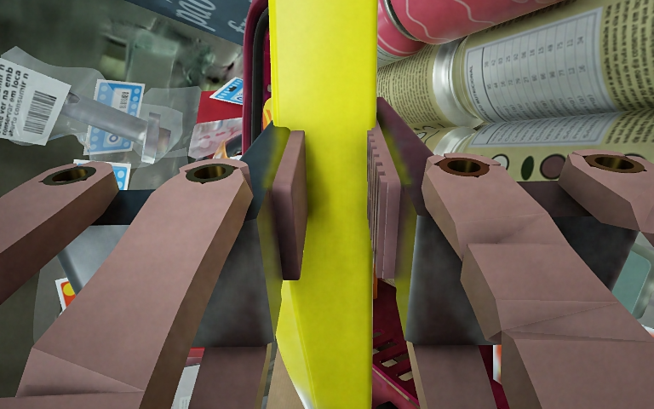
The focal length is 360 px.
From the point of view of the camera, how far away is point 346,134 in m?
0.08

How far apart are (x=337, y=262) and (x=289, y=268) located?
0.083 feet

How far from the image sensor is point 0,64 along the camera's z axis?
0.951 ft

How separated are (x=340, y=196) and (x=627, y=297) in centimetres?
11.2

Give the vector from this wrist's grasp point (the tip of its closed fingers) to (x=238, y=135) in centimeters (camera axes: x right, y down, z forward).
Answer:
(-11.0, -6.3, 32.9)

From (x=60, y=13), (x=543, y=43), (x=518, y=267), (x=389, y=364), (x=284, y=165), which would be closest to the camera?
(x=518, y=267)

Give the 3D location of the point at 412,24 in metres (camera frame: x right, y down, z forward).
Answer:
(0.047, -0.099, 0.198)

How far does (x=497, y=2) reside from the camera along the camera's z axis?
0.16 m

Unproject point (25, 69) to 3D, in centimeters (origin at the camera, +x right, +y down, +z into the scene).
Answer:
(-24.9, -11.1, 29.7)

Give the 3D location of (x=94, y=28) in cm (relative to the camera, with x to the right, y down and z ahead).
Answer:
(-31.9, -24.2, 49.6)

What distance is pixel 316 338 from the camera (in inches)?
3.59

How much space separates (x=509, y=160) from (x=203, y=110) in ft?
1.15

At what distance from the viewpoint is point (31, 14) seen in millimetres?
463

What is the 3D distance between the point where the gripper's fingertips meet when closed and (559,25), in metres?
0.13

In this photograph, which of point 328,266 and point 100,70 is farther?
point 100,70

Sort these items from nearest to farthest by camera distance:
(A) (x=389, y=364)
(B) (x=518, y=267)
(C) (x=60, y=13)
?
(B) (x=518, y=267)
(A) (x=389, y=364)
(C) (x=60, y=13)

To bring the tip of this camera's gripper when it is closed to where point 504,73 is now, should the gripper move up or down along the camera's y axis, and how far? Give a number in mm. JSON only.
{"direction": "up", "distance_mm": 46}

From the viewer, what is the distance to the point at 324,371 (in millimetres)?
93

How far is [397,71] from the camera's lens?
25.8 centimetres

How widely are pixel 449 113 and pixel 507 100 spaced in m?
0.05

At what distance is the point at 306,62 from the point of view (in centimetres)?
7.8

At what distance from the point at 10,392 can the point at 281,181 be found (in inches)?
25.62

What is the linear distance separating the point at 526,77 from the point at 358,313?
0.15m

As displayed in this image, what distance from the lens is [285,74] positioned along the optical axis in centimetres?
7.9

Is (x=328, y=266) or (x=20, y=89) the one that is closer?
(x=328, y=266)

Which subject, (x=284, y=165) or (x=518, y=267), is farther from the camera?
(x=284, y=165)

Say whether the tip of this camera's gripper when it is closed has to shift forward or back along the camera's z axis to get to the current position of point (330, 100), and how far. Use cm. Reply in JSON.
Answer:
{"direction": "back", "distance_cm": 2.9}
